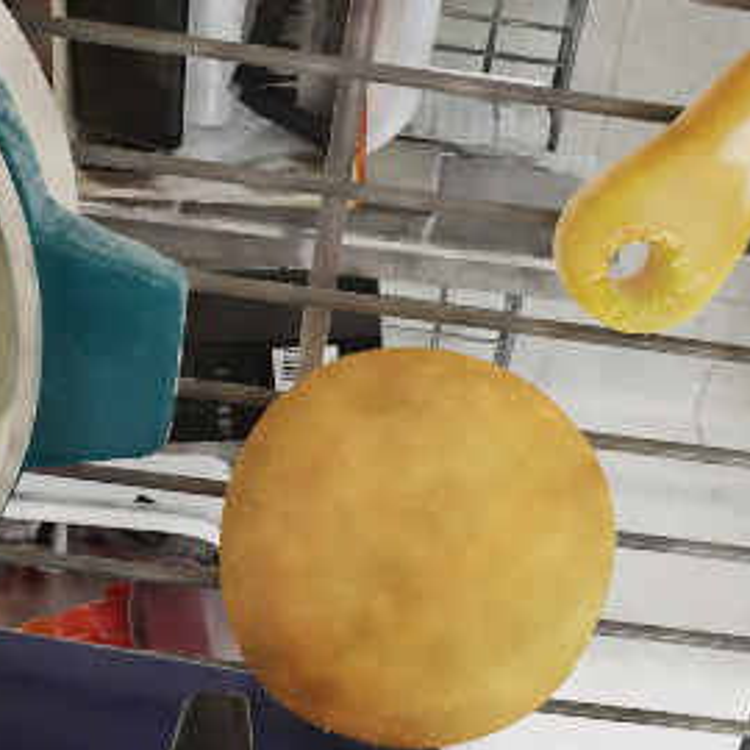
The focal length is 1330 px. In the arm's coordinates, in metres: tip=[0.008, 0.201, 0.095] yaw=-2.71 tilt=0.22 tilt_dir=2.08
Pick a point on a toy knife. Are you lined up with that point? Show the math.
Toy knife: at (709, 151)
Spot straight below the gripper: (542, 618)
Offset right in the image ≈ 0.028 m
Offset up in the image ≈ 0.059 m
Image right, in the arm's axes = (cos(yaw), sin(yaw)) = (cos(-2.71), sin(-2.71)) = (-0.908, -0.418)
Image up, in the arm's axes = (-sin(yaw), cos(yaw)) = (0.418, -0.908)
Move = offset right × image right + offset up × image up = 0.028 × (-0.908, -0.418) + 0.059 × (0.418, -0.908) = (-0.001, -0.065) m
Target = tip + move = (0.008, 0.201) + (-0.001, -0.065) = (0.007, 0.136) m
Distance to move = √((-0.001)² + (-0.065)²) = 0.065 m
Lined up (within 0.02 m)? 0.065 ≥ 0.02, so no
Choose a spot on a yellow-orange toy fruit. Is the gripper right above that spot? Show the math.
Yellow-orange toy fruit: at (420, 559)
Spot straight below the gripper: (542, 618)
Offset right in the image ≈ -0.018 m
Offset up in the image ≈ 0.011 m
Image right, in the arm's axes = (cos(yaw), sin(yaw)) = (cos(-2.71), sin(-2.71)) = (-0.908, -0.418)
Image up, in the arm's axes = (-sin(yaw), cos(yaw)) = (0.418, -0.908)
Move = offset right × image right + offset up × image up = -0.018 × (-0.908, -0.418) + 0.011 × (0.418, -0.908) = (0.021, -0.002) m
Target = tip + move = (0.008, 0.201) + (0.021, -0.002) = (0.029, 0.199) m
Distance to move = √(0.021² + (-0.002)²) = 0.021 m
Lined up (within 0.02 m)? 0.021 ≥ 0.02, so no
